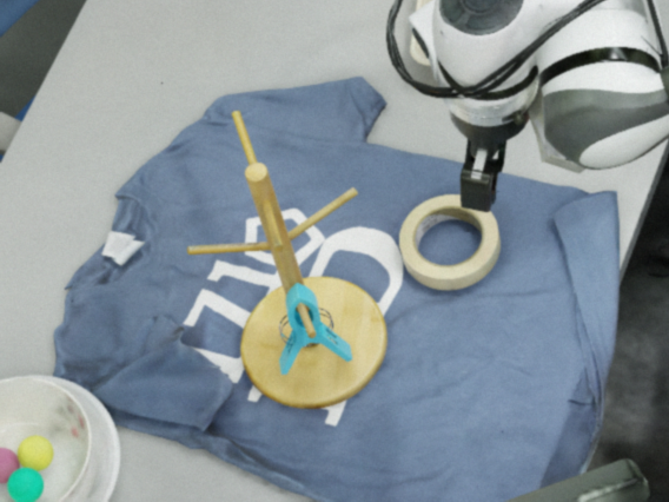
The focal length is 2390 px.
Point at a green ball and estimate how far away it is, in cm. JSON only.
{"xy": [20, 487], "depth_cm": 257.5}
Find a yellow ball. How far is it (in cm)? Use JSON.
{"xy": [37, 455], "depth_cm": 259.5}
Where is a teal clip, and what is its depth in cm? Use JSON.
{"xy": [325, 332], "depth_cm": 258.3}
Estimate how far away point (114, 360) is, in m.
2.697
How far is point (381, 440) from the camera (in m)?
2.591
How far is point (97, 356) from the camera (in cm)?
270.3
